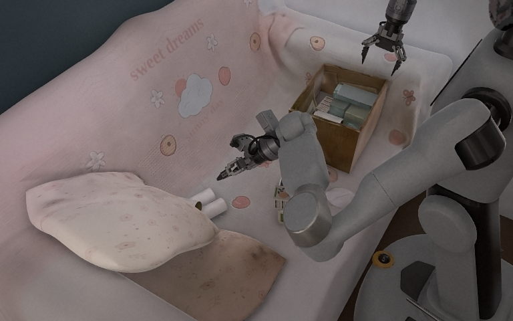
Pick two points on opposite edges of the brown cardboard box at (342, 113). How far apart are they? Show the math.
True size: about 29.8 cm
Endpoints: (302, 91), (373, 130)
Apparent size = sqrt((373 - 302)^2 + (130 - 91)^2) = 81 px
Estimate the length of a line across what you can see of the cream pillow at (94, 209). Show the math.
True size: about 38.9 cm
Endpoints: (44, 183), (180, 253)
Apparent size = sqrt((180 - 44)^2 + (253 - 183)^2) = 153 px
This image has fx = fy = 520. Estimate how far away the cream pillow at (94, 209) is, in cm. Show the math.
Distance from the camera = focal length * true size / apparent size = 520 * 38.9 / 153 = 132.2 cm
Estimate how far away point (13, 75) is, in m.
1.406
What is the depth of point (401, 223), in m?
2.165
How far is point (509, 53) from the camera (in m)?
1.011
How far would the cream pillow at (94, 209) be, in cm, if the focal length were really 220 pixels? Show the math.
Distance from the camera = focal length * true size / apparent size = 220 * 38.9 / 153 = 55.9 cm
